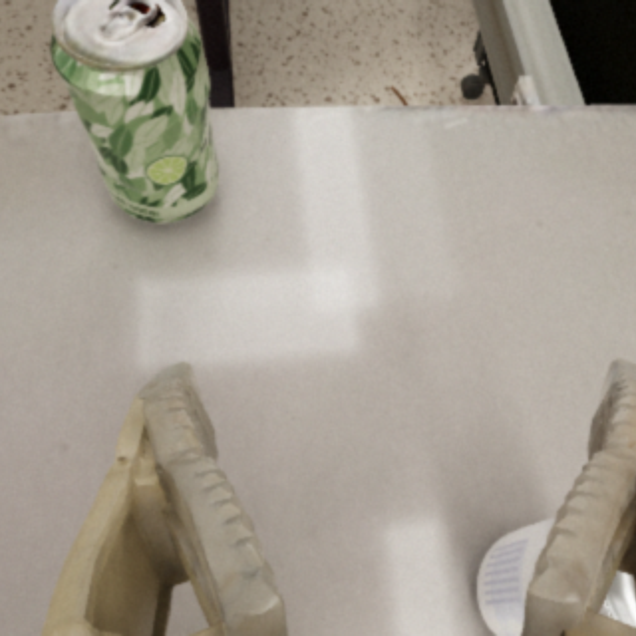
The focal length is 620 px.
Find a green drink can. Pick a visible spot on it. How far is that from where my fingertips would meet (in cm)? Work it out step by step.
Where the fingertips would meet: pixel (400, 372), depth ≈ 17.9 cm
Green drink can: pixel (134, 60), depth ≈ 25.3 cm
Ahead = object depth - fingertip depth = 25.3 - 17.9 = 7.4 cm
Right of the fingertips ≈ -10.9 cm
Down from the fingertips ≈ -12.1 cm
Distance = sqrt(ahead^2 + right^2 + down^2) = sqrt(7.4^2 + (-10.9)^2 + (-12.1)^2) = 17.9 cm
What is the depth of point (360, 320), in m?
0.350
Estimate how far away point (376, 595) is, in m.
0.291
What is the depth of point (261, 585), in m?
0.094
